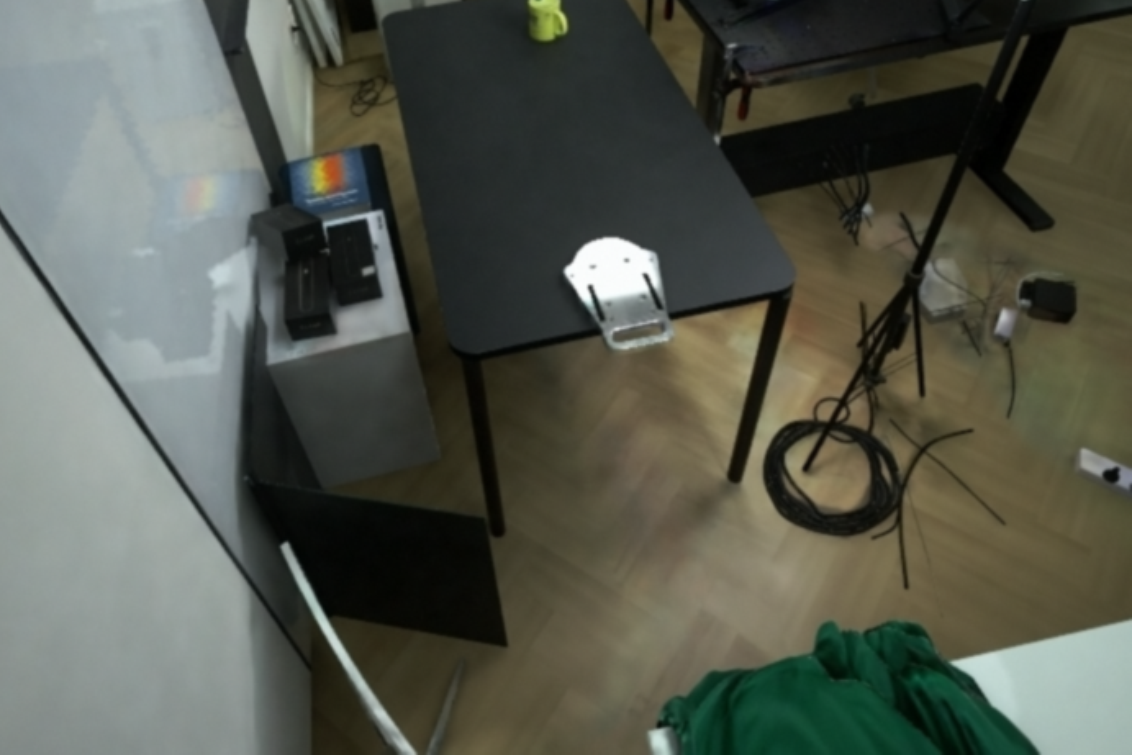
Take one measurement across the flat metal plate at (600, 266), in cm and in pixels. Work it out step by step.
Actual size ≈ 15.9 cm
Edge pixels: (581, 305), (661, 286)
Size in pixels = √((661 − 581)² + (305 − 286)²) = 82 px
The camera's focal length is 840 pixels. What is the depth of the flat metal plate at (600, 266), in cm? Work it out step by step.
Depth = focal length × actual size ÷ size in pixels = 840 × 15.9 ÷ 82 = 162.9 cm
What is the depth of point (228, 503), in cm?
153.1
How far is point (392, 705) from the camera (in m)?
1.86
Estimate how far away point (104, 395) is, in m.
1.09
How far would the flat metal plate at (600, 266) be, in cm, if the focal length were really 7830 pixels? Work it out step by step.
Depth = focal length × actual size ÷ size in pixels = 7830 × 15.9 ÷ 82 = 1518.3 cm
